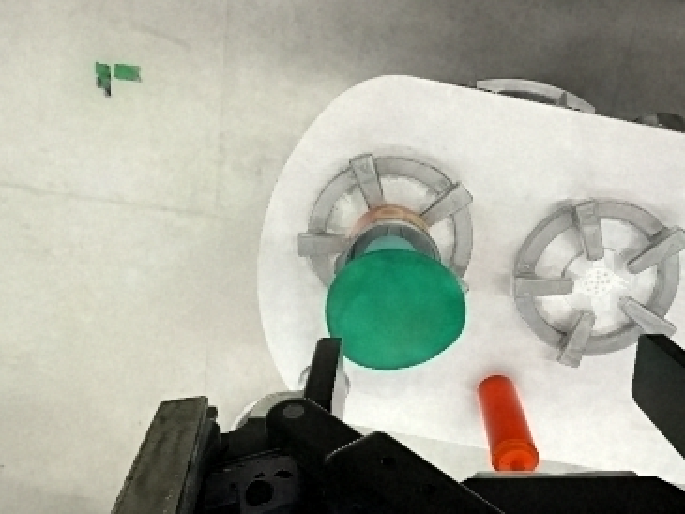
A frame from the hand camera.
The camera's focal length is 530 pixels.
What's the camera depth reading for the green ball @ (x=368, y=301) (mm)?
242 mm
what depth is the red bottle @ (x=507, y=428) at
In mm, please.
384 mm
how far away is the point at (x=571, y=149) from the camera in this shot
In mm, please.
395 mm
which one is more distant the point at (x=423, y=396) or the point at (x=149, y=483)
the point at (x=423, y=396)
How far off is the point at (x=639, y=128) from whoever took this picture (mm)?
387 mm
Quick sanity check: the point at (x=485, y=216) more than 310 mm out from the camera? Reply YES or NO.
YES
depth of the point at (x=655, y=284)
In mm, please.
417 mm
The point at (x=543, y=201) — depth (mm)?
408 mm
